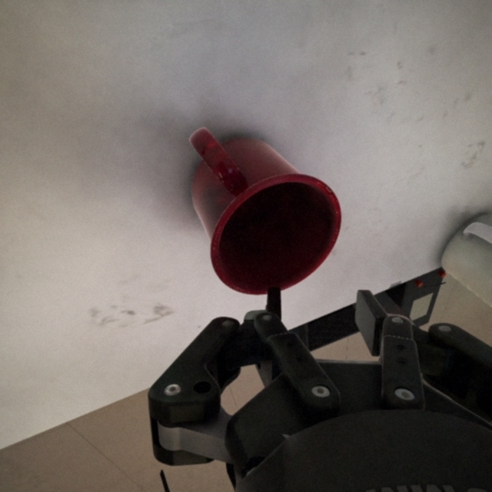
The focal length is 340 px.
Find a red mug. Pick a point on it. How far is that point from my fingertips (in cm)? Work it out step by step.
Where the fingertips would meet: at (317, 302), depth ≈ 20.6 cm
Red mug: at (264, 215), depth ≈ 32.7 cm
Ahead = object depth − fingertip depth = 32.7 − 20.6 = 12.1 cm
Right of the fingertips ≈ -2.6 cm
Down from the fingertips ≈ -6.4 cm
Straight-line distance = √(ahead² + right² + down²) = √(12.1² + (-2.6)² + (-6.4)²) = 13.9 cm
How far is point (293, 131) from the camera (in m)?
0.290
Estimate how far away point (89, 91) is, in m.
0.222
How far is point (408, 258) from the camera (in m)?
0.461
